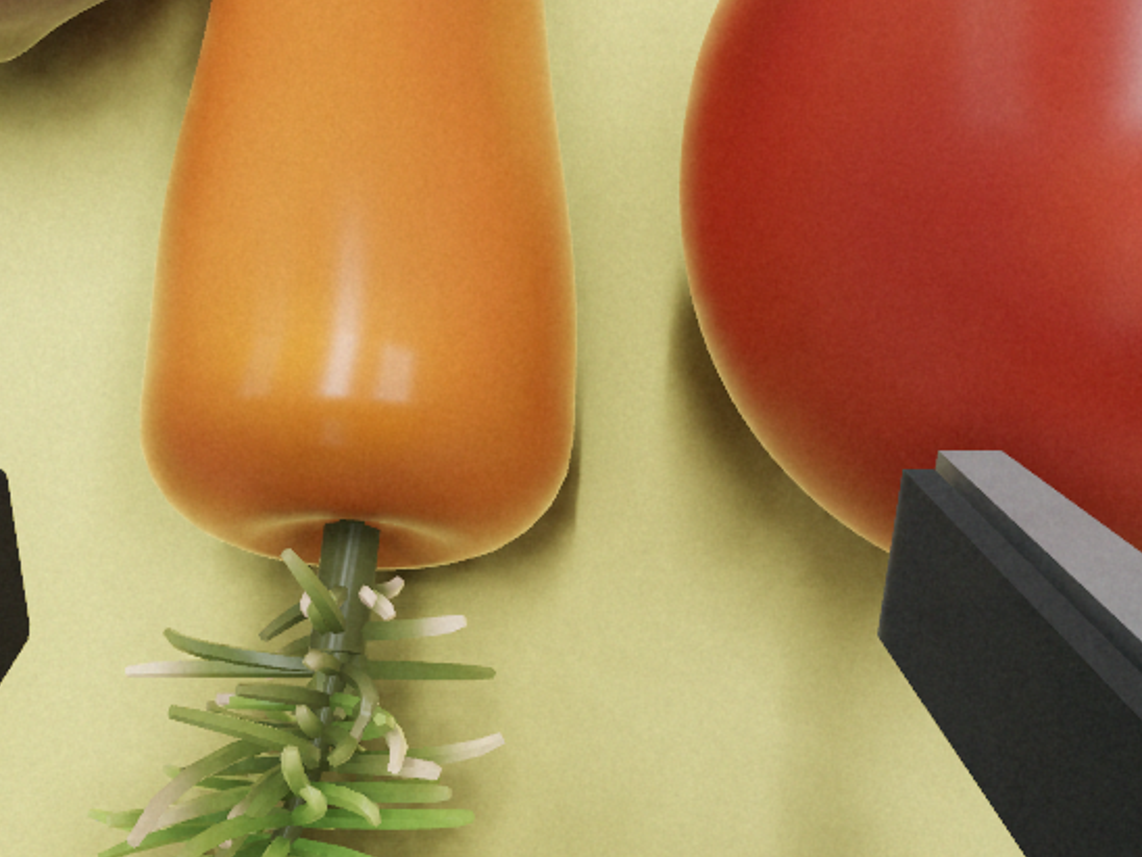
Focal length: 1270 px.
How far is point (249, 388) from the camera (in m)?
0.116
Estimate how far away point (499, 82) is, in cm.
12.9
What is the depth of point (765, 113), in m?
0.099
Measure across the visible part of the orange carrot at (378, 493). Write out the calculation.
Actual size ~ 4.1 cm
Opposite edges: (141, 449), (535, 523)
Apparent size = sqrt((535 - 141)**2 + (523 - 449)**2) = 401 px
